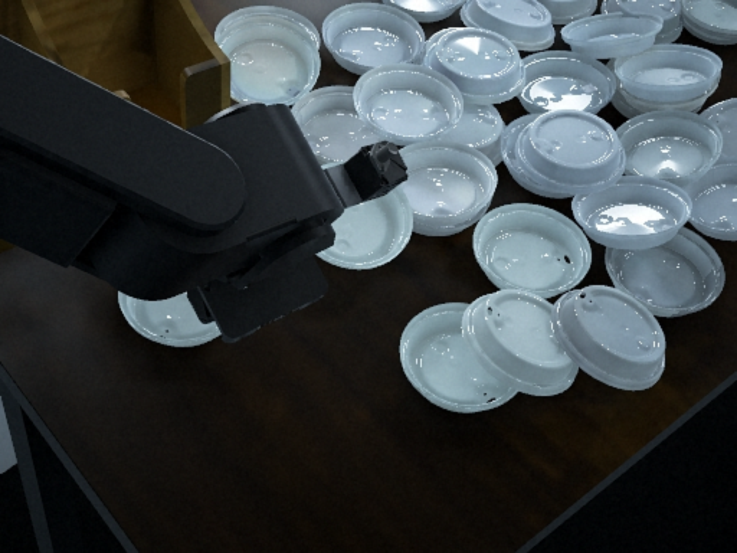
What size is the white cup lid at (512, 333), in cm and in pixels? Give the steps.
Real span: about 8.0 cm
Endpoints: (495, 292), (539, 395)
Span in the image = sqrt((539 - 495)^2 + (395 - 292)^2) = 112 px
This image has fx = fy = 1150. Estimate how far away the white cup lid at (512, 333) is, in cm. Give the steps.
Distance from the camera = focal length * real span / span in the image = 1150 * 8.0 / 112 = 82.1 cm
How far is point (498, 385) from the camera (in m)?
0.802
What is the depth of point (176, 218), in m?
0.476
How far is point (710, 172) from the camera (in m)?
0.948
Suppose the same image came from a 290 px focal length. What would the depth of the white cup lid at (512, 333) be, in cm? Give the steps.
Distance from the camera = focal length * real span / span in the image = 290 * 8.0 / 112 = 20.7 cm
